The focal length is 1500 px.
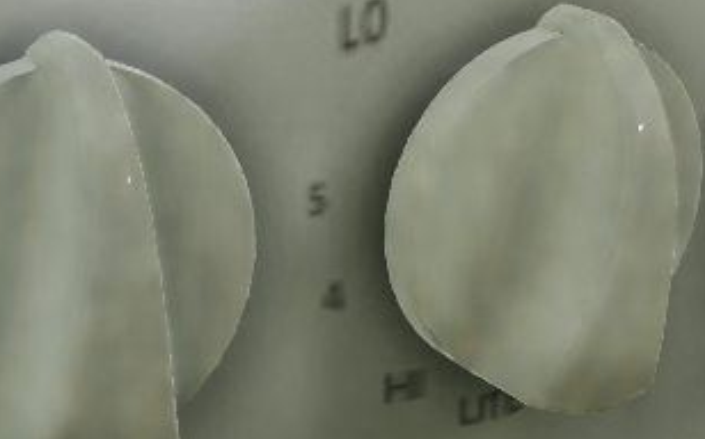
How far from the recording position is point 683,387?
25.1cm

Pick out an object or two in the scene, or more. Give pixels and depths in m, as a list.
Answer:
- knob (67, 209): 0.163 m

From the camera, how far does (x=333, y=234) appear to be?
0.21 meters

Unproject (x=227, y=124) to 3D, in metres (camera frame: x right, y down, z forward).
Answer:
(-0.017, -0.013, 0.200)

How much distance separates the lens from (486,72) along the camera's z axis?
0.662ft

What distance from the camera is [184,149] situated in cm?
18.1

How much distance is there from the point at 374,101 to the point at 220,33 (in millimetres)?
25

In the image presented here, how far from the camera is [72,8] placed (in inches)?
7.30

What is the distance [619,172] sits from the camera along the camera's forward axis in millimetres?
196

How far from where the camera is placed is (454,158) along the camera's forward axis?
20.2 centimetres

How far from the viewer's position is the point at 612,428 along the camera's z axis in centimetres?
24.6

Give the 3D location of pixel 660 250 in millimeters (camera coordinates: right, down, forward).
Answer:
(40, 4, 200)
